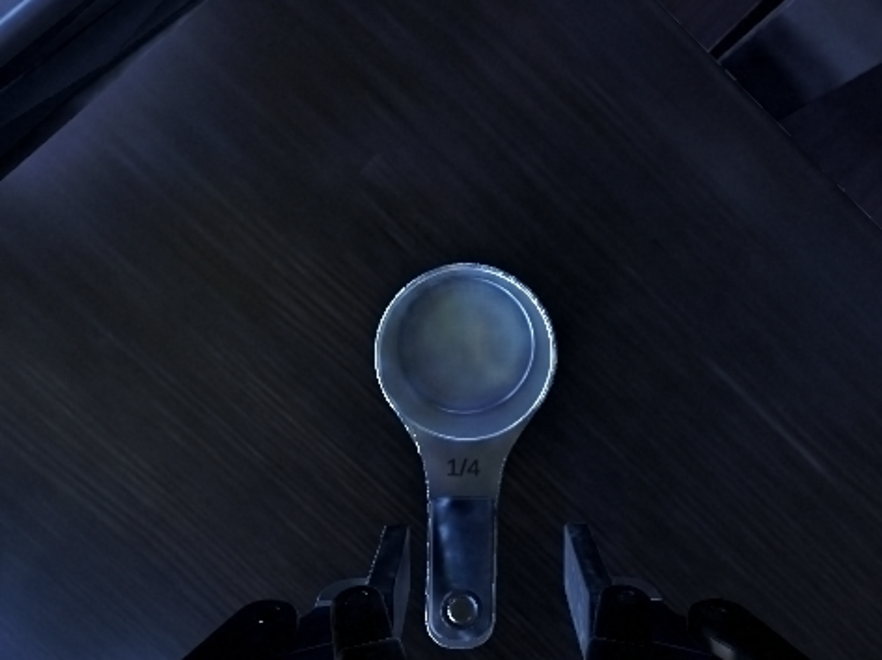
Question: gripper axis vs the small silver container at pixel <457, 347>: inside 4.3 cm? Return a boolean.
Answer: False

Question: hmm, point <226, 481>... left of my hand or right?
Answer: Left.

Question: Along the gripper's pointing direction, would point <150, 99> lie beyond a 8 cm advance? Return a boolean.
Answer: False

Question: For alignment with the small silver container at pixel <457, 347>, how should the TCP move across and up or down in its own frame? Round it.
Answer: 1 cm to the left / 6 cm up.

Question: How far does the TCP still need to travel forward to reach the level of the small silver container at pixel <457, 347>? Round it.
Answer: Approx. 3 cm.

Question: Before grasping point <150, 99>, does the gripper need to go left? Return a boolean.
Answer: True

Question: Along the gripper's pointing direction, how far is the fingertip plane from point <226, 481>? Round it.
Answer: Approx. 3 cm.

